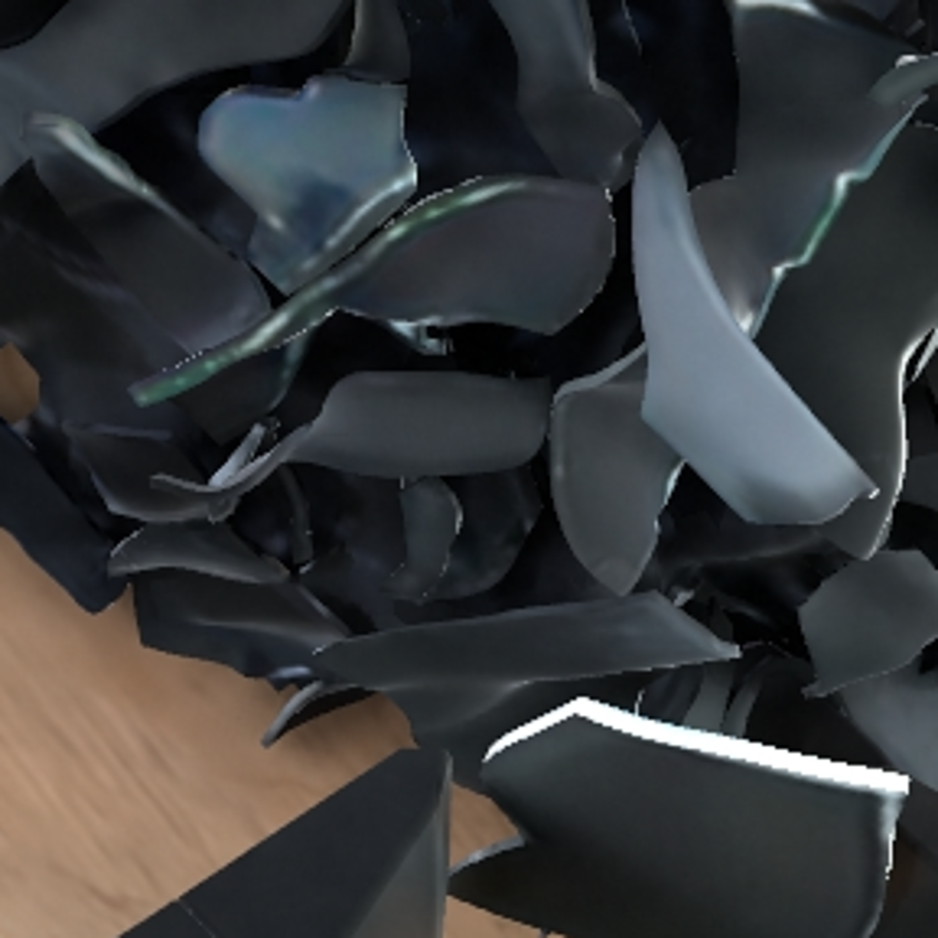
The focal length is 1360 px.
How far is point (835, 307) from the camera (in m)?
0.152
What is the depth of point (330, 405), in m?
0.150
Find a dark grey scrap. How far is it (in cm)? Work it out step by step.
Location: (639, 841)
Opposite edges: (508, 818), (872, 931)
Size in the image = √((872 - 508)² + (931 - 818)²) = 381 px
True size ≈ 2.8 cm
Depth = focal length × true size / size in the image = 1360 × 2.8 / 381 = 10.0 cm
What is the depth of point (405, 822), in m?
0.090
